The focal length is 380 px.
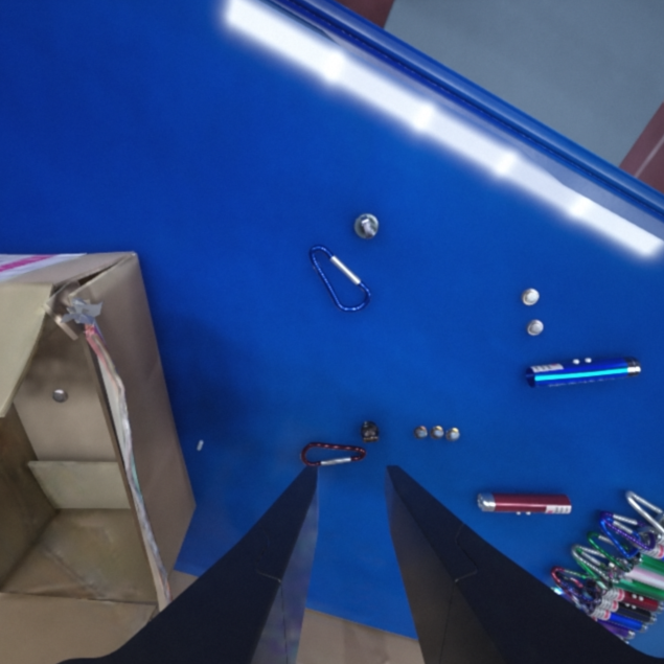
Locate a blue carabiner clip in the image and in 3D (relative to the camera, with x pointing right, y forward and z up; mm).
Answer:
(322, 275), at (-5, 209, 31)

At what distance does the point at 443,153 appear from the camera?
0.19 m

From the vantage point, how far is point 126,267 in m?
0.19

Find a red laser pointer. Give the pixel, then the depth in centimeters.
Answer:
(505, 500), 26.9 centimeters

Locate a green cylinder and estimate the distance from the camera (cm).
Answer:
(649, 561), 29.3 cm

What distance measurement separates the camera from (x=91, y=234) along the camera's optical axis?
20.4cm

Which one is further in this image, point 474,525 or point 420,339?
point 474,525

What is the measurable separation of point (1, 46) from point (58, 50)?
0.03m

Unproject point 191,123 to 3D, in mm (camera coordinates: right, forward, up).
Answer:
(-68, 182, 101)

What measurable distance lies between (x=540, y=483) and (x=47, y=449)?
13.78 inches

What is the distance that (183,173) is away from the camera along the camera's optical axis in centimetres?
19.1

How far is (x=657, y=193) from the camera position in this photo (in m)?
0.19

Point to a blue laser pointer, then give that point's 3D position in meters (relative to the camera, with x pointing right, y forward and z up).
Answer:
(596, 371), at (0.157, 0.223, -0.024)

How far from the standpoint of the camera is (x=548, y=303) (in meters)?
0.22

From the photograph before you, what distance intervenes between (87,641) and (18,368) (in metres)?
0.18

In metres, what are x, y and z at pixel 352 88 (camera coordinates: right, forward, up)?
(0.010, 0.176, 0.114)

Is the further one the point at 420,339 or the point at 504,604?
the point at 420,339

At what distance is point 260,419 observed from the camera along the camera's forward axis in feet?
0.83

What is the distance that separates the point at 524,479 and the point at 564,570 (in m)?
0.10

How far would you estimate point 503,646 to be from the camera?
0.05 meters

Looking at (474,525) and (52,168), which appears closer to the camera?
(52,168)
